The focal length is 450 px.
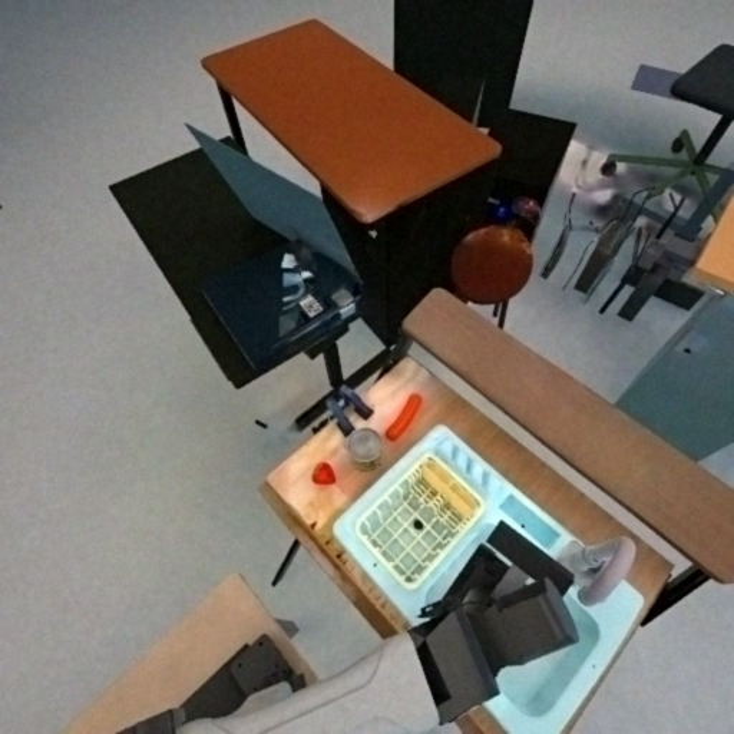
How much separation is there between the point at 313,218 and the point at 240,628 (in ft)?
2.629

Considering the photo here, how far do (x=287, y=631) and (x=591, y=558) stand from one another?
0.914m

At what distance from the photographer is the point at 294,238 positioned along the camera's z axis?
1.238 m

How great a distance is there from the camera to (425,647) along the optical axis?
0.371 m

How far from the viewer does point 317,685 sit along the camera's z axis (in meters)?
0.339

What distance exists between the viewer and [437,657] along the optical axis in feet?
1.199

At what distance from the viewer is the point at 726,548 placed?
0.657m

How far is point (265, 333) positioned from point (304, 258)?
0.247 metres

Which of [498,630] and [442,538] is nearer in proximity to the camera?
[498,630]

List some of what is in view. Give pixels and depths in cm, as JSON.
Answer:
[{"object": "stool", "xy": [489, 270], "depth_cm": 146.6}, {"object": "gray faucet spout", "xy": [618, 569], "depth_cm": 49.4}, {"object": "yellow dish rack", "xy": [443, 485], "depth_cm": 72.7}, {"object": "orange red toy sausage", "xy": [413, 407], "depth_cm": 86.7}]

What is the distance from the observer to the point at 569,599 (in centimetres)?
65.3

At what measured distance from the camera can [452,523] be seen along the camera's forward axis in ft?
2.403

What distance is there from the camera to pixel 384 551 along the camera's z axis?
2.410ft

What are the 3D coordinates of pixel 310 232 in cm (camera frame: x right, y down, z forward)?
(-13.8, -32.6, 110.0)

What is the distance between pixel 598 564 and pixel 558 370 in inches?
13.03

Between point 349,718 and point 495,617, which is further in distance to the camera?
point 495,617

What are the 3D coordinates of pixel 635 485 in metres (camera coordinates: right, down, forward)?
(0.421, 0.185, 0.708)

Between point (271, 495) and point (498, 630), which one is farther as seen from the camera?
point (271, 495)
